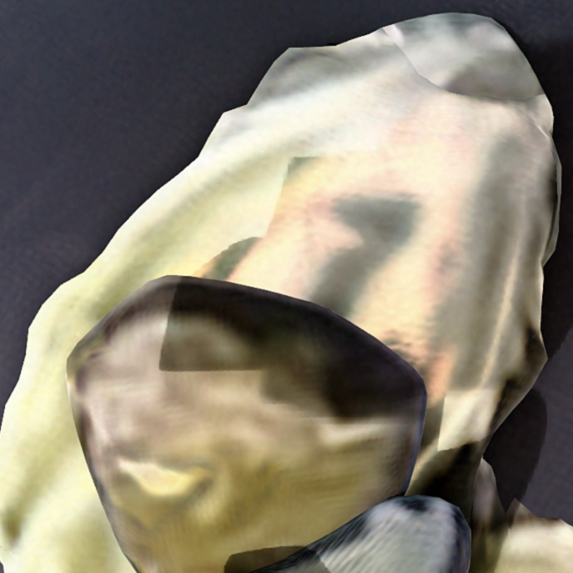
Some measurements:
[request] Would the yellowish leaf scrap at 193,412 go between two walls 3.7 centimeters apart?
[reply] No
